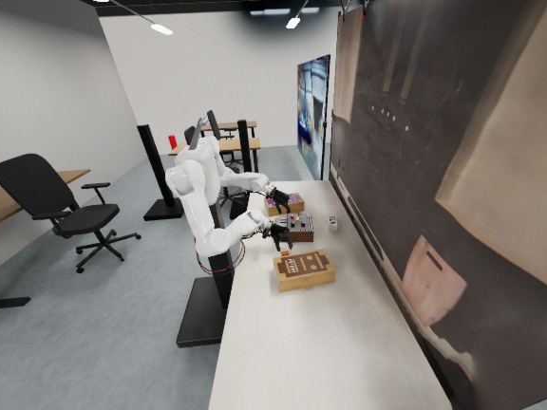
- greater camera distance (the brown panel at (281, 268), pixel (538, 154)): The brown panel at (281, 268).
- pixel (444, 308)/the wooden box at (317, 279) closer to camera: Pixel (444, 308).
- larger camera distance pixel (151, 285) or pixel (301, 214): Pixel (151, 285).
- true distance the wooden box at (317, 279) to the brown panel at (281, 268): 17.4 centimetres.
- pixel (444, 308)–pixel (371, 161) distance: 74.6 centimetres.
- pixel (541, 46) to pixel (151, 285) straight line: 251.9 centimetres.
- sensor-to-pixel (371, 161) distance: 116.2 centimetres.
- pixel (79, 229) camera depth: 199.7 centimetres.
